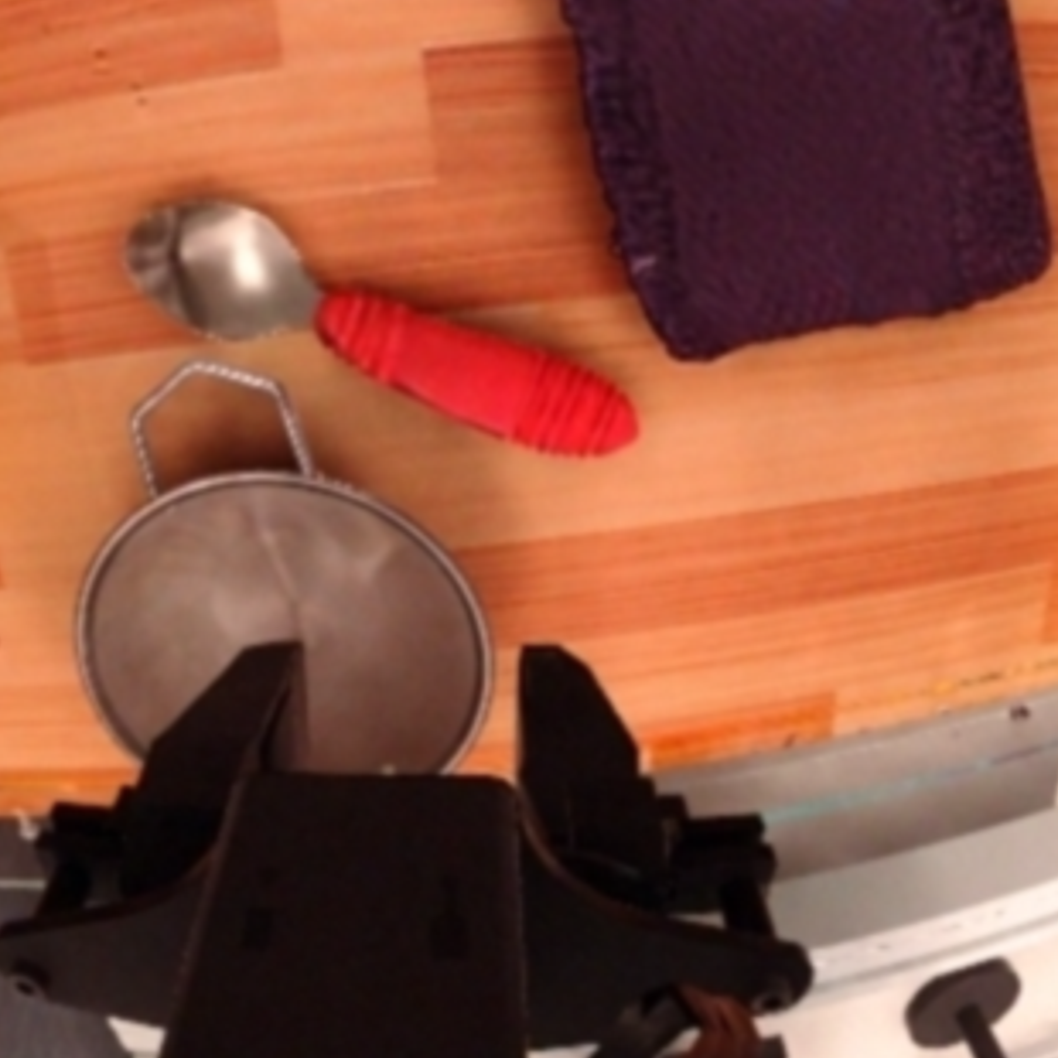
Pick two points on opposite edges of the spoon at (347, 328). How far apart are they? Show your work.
True size ≈ 12.2 cm
Edges: (133, 228), (613, 453)
Size in pixels = sqrt((613 - 133)^2 + (453 - 228)^2) = 530 px
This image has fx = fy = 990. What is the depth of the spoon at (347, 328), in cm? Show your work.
Depth = focal length * true size / size in pixels = 990 * 12.2 / 530 = 22.8 cm
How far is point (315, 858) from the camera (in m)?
0.08
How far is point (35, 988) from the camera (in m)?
0.10
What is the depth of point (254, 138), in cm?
21.4
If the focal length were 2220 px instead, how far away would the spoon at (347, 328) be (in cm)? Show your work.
Depth = focal length * true size / size in pixels = 2220 * 12.2 / 530 = 51.1 cm
